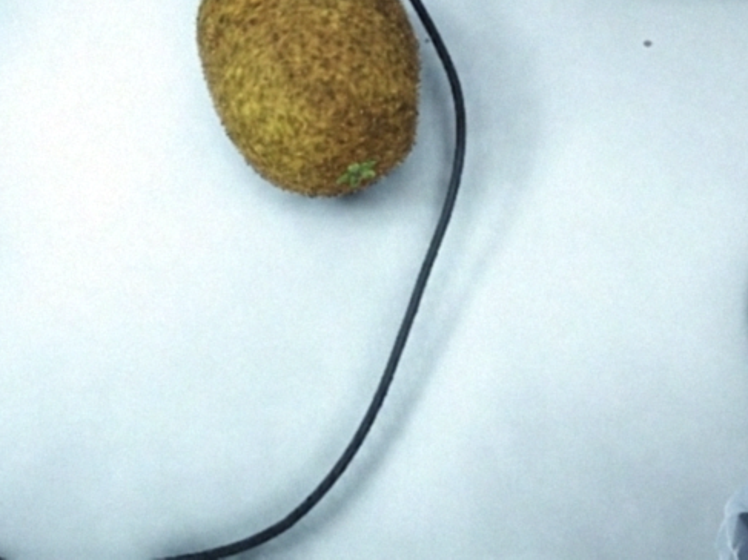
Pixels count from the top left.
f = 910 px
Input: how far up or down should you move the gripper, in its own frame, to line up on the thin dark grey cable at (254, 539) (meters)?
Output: down 0.09
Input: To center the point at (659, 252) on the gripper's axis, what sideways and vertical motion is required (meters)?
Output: right 0.08, then down 0.04
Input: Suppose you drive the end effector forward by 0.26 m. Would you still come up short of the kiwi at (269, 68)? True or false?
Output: False.
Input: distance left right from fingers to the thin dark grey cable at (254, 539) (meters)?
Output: left 0.02
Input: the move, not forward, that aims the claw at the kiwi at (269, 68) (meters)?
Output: left 0.02, then up 0.01
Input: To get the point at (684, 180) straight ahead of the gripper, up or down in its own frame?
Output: down
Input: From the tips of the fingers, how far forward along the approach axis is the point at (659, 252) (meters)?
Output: 0.13
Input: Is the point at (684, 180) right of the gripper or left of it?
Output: right
